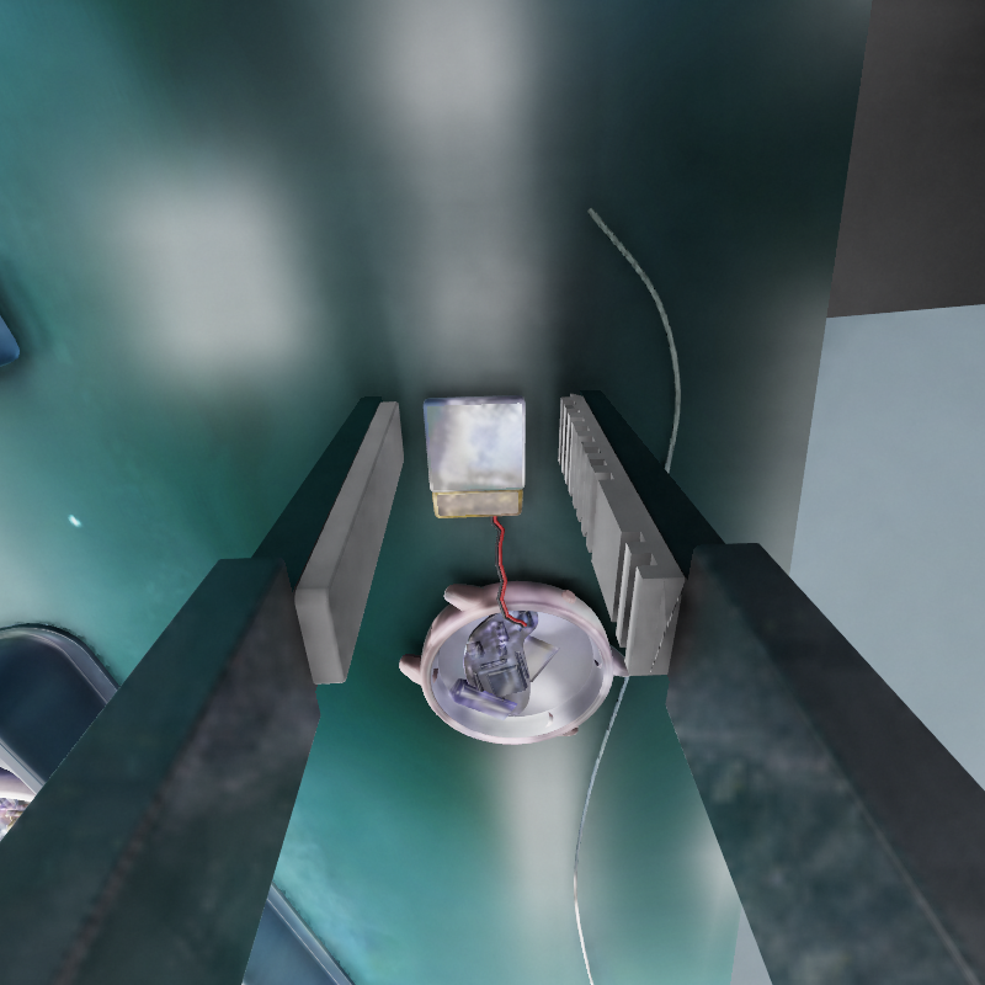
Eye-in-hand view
Before grasping, in my camera's picture, do I need to go up or down to point straight at the spot at 863,25? Tell me briefly.
Answer:
Needs to go up.
Is the spot at 775,408 less than 3 cm away from the gripper tips or not?
Answer:
No.
Give the two-axis move, ignoring depth, that centers the gripper on the spot at 500,269. Tell me briefly.
Answer:
About 0.3 cm to the right and 2.6 cm up.
Give me the side offset to the spot at 863,25, measured from the fingertips. Tell me briefly.
Answer:
From here, 5.4 cm to the right.
What depth does the camera see the spot at 863,25 at? Answer in a sentence.
Answer:
Its depth is about 7.9 cm.
